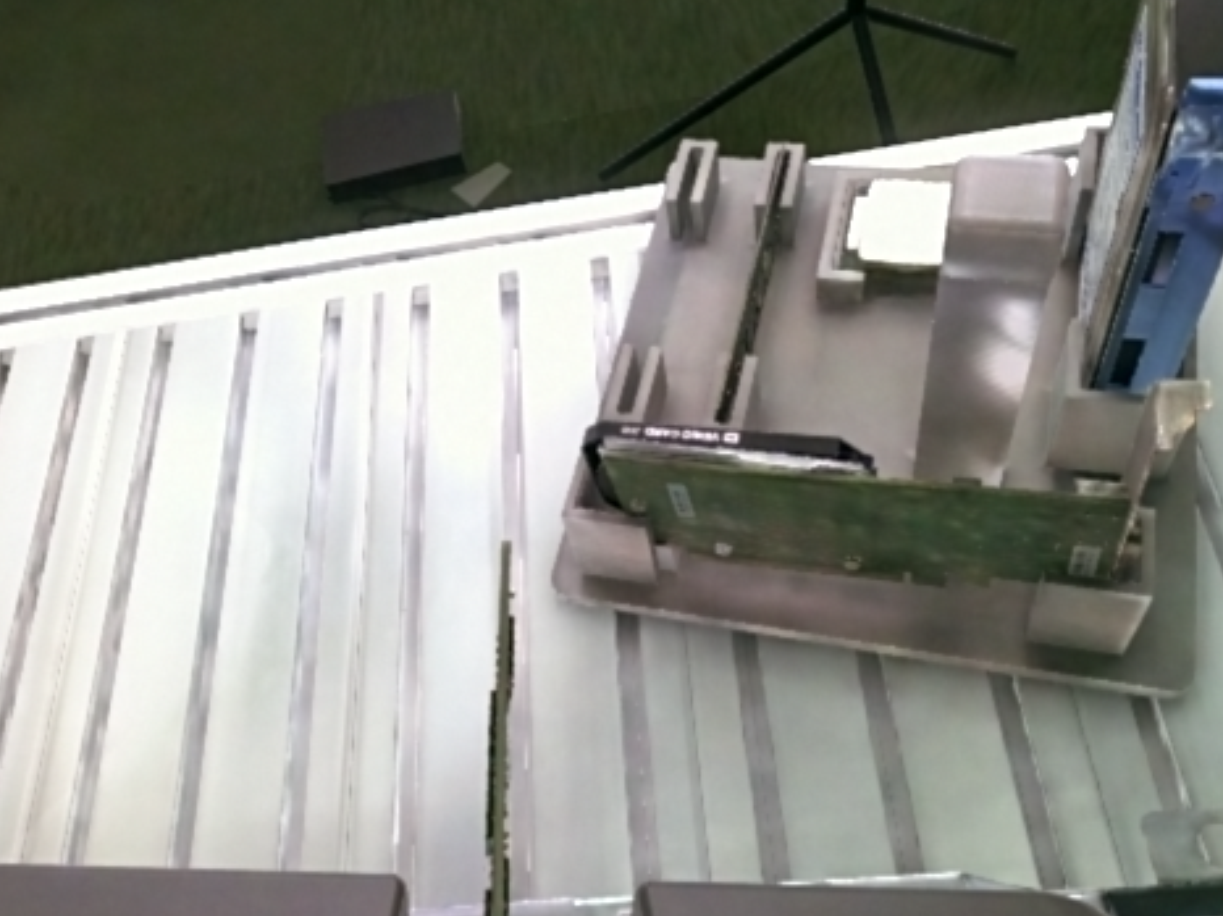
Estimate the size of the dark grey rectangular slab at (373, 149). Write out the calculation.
Real size ≈ 20.9 cm
Opposite edges: (322, 161), (461, 130)
Apparent size = sqrt((461 - 322)^2 + (161 - 130)^2) = 142 px
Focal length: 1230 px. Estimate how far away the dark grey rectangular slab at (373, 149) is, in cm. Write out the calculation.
Distance = focal length * real size / apparent size = 1230 * 20.9 / 142 = 181.0 cm
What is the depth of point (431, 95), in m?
1.84
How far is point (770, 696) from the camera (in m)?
0.41
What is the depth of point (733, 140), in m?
1.72
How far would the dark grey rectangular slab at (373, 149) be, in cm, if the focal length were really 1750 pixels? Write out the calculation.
Distance = focal length * real size / apparent size = 1750 * 20.9 / 142 = 257.6 cm
